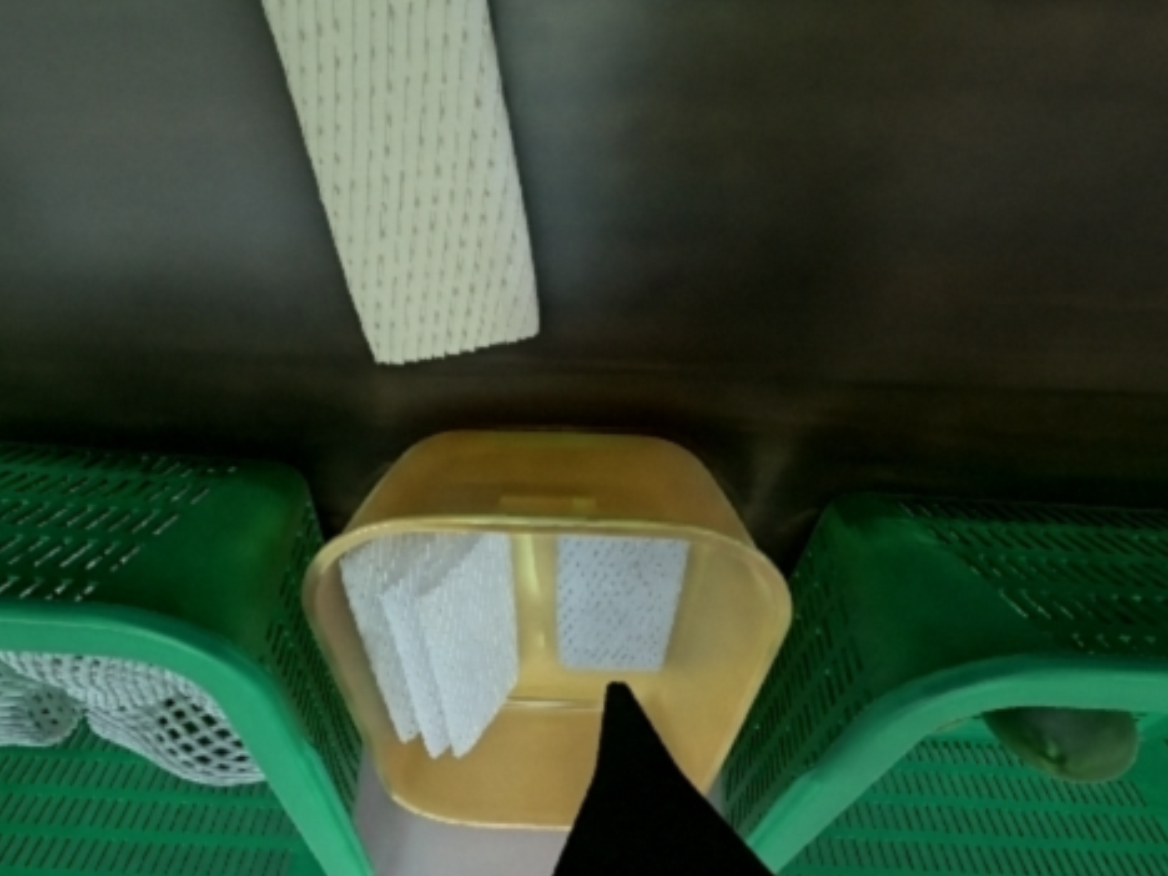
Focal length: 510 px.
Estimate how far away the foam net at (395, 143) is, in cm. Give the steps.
Actual size ≈ 5.6 cm
Edges: (312, 158), (509, 123)
Apparent size = √((509 − 312)² + (158 − 123)²) = 200 px
Distance from the camera = focal length × actual size ÷ apparent size = 510 × 5.6 ÷ 200 = 14.3 cm
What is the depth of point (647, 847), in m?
0.075
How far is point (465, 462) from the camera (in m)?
0.174
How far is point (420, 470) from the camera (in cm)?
17.2
